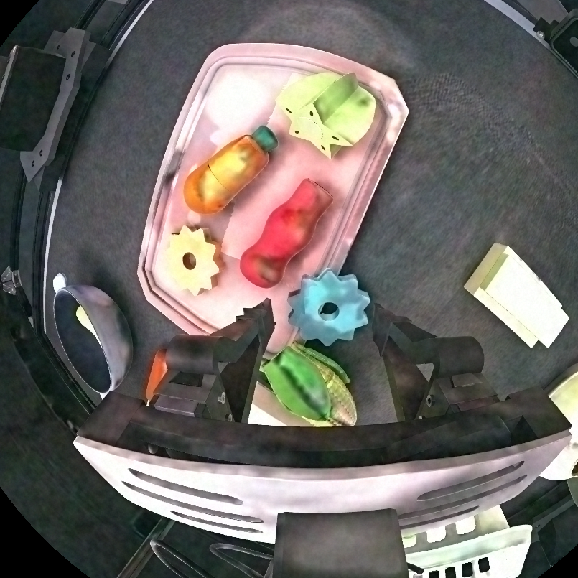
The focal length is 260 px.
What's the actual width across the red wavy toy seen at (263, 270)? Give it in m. 0.026 meters
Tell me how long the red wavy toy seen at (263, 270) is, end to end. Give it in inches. 2.7 inches
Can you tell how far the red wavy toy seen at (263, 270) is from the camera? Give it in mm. 150 millimeters
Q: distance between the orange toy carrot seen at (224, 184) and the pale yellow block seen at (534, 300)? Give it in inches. 7.7 inches
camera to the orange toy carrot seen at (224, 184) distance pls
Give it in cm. 14.4 centimeters
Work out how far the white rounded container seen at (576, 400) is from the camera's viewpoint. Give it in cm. 11.5 centimeters
